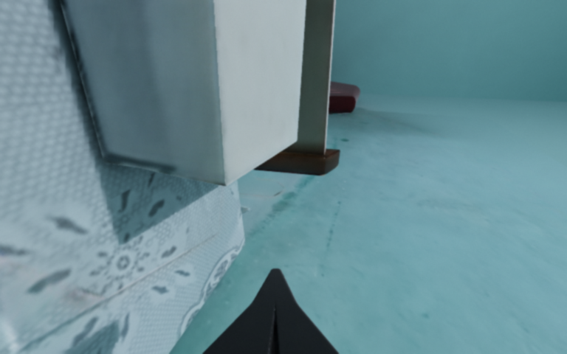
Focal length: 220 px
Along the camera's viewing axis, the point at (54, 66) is 11.8 cm out.
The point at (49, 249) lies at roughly 12.9 cm from the camera.
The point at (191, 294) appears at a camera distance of 26.1 cm.
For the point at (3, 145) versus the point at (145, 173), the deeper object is the point at (145, 173).
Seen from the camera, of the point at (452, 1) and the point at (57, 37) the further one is the point at (452, 1).
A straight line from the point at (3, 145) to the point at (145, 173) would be 7.7 cm long.
